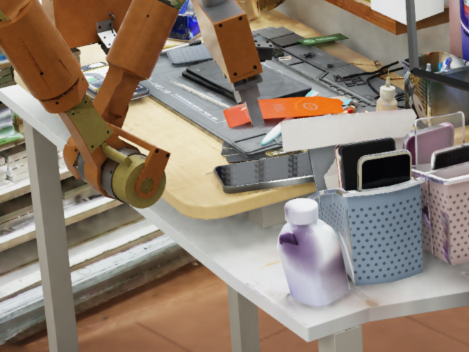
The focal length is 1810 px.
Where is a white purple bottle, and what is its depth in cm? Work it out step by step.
Pixel: (324, 277)
Endpoints: (303, 224), (322, 307)
Apparent size = √((322 - 303)² + (307 - 224)²) = 85 px
Real size ≈ 10.3 cm
Depth = focal length · real size / apparent size = 1810 · 10.3 / 85 = 219.3 cm
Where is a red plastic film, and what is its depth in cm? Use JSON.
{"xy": [331, 106], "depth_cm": 258.5}
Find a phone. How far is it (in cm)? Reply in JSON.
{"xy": [374, 173], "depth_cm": 219.8}
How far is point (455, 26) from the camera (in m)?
2.56
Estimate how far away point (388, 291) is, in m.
2.23
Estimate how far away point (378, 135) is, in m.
2.37
